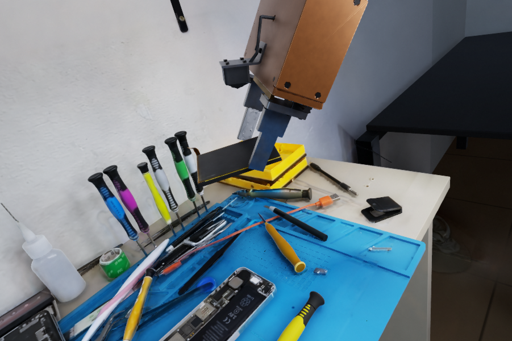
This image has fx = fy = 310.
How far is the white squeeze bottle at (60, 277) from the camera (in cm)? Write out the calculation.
Actual size: about 6.8 cm
Edge pixels: (43, 256), (76, 297)
Size in pixels = sqrt((76 - 43)^2 + (297 - 256)^2) = 53 px
Distance = focal length * actual size / size in pixels = 310 * 6.8 / 53 = 39.8 cm
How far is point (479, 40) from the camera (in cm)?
149.7
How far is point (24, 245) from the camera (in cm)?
35.5
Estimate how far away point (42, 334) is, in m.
0.317
